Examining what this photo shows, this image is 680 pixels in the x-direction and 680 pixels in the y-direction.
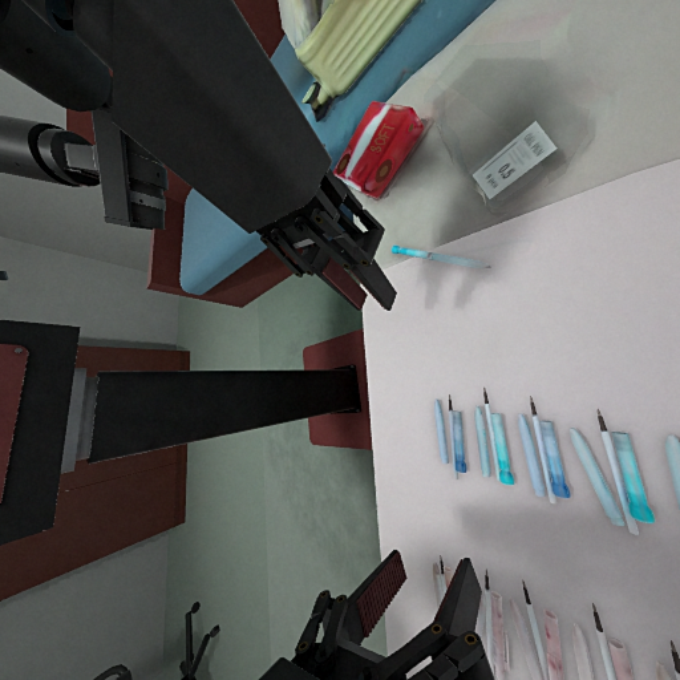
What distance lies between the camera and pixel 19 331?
1.190 feet

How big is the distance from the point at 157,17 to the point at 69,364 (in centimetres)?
52.3

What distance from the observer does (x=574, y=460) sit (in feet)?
0.791

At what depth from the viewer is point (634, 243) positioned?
0.748 feet

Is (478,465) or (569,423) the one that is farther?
(478,465)

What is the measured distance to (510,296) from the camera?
0.952 feet

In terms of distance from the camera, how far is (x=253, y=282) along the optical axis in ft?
4.622

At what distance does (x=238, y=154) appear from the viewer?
4.95 inches

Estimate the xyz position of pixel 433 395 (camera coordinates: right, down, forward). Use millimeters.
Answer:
(137, 81, 341)

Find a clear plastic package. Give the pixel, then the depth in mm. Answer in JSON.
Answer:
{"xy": [472, 106], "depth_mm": 311}

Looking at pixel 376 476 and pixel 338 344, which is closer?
pixel 376 476

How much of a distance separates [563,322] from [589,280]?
0.047m

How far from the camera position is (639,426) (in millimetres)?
216

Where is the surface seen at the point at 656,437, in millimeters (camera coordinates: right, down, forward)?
(285, 88, 209)

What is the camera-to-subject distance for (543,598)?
24.6 centimetres

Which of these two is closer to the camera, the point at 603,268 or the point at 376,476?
the point at 603,268

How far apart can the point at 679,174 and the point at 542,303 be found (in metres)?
0.146

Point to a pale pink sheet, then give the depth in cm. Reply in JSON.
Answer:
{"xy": [607, 303], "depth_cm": 23.6}

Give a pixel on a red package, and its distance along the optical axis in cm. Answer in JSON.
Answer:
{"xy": [387, 152], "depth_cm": 37.7}

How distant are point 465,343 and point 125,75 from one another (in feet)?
1.205
